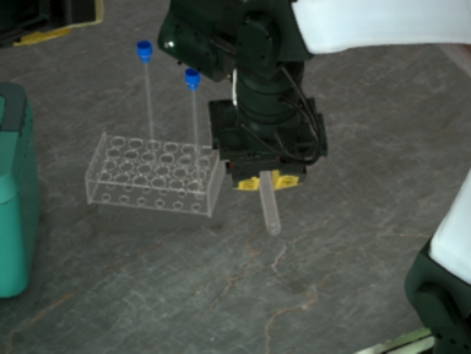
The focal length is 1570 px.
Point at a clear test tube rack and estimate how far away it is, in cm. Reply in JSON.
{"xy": [139, 167], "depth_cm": 165.9}
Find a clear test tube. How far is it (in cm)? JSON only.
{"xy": [268, 212], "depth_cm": 144.1}
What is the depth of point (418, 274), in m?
1.334
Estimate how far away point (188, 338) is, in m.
1.477
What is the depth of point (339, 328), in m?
1.488
